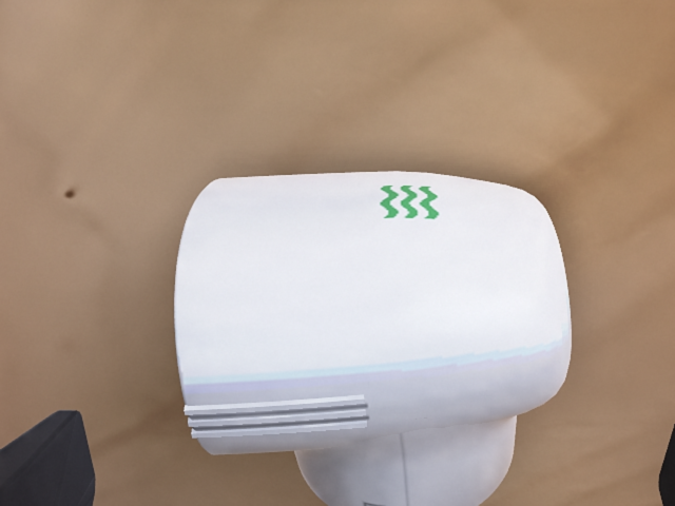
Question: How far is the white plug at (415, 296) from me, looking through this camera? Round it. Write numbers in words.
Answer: Ten centimetres

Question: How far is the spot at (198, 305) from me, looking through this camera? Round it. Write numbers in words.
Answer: Ten centimetres

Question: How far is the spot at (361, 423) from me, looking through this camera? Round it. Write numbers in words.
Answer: Ten centimetres

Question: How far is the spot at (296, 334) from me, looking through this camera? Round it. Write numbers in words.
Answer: Ten centimetres

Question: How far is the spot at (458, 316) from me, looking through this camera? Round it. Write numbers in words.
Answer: Ten centimetres

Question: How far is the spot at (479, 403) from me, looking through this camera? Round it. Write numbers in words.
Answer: Ten centimetres

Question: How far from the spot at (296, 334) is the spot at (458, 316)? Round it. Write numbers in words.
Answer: Two centimetres

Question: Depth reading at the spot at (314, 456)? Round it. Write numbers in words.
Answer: Twelve centimetres

